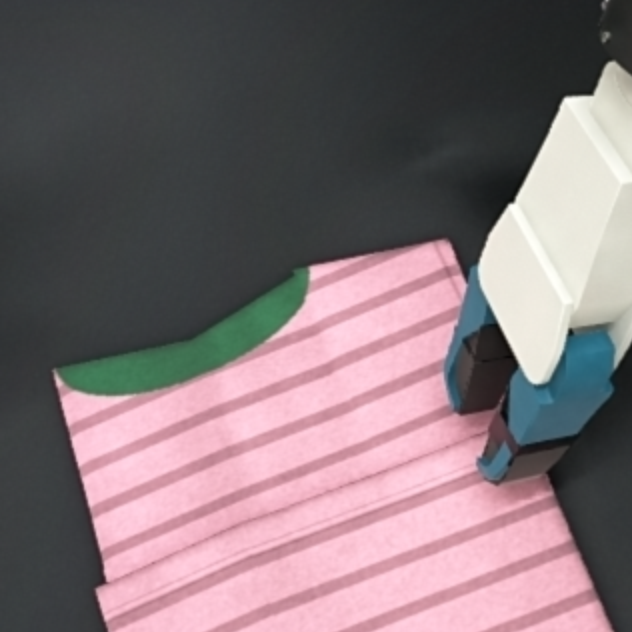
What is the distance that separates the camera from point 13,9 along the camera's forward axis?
2.284 feet

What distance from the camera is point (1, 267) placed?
0.605m

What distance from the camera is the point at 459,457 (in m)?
0.468

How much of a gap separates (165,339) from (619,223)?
32.2 centimetres

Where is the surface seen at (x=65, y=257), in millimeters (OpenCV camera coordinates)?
(-157, -36, 597)

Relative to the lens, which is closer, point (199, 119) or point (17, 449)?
point (17, 449)

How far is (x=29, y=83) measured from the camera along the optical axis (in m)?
0.664

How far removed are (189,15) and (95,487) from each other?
1.104ft

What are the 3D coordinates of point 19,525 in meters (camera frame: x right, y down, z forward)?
(-0.168, 0.120, 0.528)

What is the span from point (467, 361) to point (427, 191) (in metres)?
0.162

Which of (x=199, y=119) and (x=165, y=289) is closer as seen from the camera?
(x=165, y=289)

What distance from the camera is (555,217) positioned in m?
0.332

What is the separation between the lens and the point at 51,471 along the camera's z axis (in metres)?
0.537

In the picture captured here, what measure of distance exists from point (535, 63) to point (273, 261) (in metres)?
0.209

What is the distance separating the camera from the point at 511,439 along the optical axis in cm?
38.6

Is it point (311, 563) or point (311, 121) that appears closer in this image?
point (311, 563)

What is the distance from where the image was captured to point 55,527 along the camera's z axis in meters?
0.522
